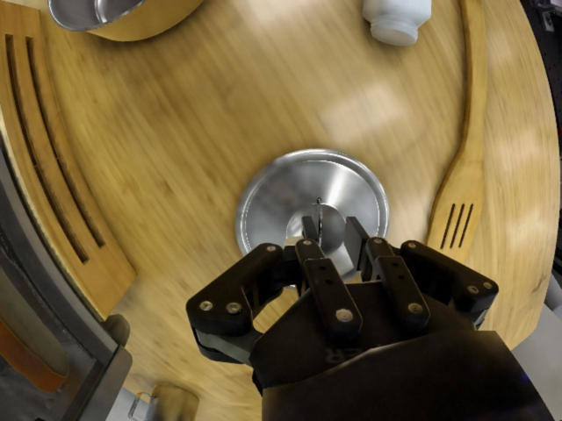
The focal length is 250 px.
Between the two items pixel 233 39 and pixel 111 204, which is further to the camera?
pixel 111 204

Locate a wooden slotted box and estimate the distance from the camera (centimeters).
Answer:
(108, 286), 16.6 centimeters

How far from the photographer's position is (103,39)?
13.2 cm

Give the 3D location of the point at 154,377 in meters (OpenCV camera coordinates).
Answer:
(-0.191, 0.251, 0.286)

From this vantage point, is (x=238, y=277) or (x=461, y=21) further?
(x=461, y=21)

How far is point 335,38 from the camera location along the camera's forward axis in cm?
14.1

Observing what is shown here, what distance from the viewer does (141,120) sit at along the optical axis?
0.524 ft

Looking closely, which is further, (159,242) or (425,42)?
(159,242)

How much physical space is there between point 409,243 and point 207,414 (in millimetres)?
451

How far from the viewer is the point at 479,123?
5.90 inches

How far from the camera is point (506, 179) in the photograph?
178 mm

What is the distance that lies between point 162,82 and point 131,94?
0.090 feet

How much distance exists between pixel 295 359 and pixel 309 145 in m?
0.139

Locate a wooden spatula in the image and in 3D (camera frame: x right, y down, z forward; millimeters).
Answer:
[450,239], at (154, 27, 193)

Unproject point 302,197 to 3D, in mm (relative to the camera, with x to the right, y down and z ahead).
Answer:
(15, -9, 176)

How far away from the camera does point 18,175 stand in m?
0.104

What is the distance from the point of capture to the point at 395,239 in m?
0.199

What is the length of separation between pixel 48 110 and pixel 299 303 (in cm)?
23.9

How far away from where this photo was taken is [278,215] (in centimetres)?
18.1
